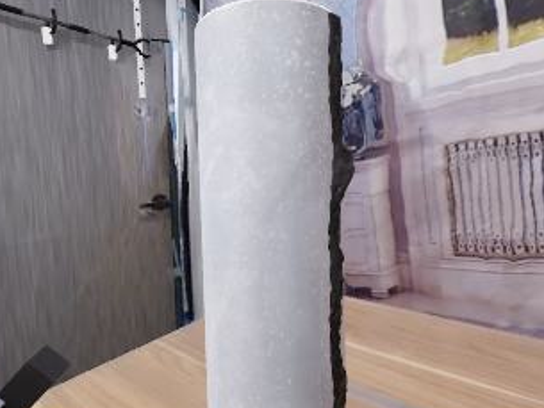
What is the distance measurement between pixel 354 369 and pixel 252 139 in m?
0.448

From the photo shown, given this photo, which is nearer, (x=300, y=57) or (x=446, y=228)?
(x=300, y=57)

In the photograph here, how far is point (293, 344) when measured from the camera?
92 mm

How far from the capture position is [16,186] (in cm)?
133.1

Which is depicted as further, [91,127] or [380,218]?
[91,127]

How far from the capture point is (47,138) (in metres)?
1.409

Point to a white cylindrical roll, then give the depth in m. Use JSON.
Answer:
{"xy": [257, 319], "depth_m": 0.091}

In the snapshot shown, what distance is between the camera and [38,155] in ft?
4.545

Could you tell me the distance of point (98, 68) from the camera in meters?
1.566

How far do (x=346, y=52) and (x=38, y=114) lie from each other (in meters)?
1.313

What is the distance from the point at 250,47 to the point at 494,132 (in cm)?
55.3

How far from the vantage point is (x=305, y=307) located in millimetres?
92

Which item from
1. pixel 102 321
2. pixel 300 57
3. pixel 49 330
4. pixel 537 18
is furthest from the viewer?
pixel 102 321

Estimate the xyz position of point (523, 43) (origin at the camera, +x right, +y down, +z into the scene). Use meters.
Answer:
(0.353, -0.227, 0.498)

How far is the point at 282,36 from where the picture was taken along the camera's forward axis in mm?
87

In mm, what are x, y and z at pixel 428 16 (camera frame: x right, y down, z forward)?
(251, -302, 564)

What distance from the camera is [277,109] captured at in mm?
88

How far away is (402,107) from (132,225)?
4.899 ft
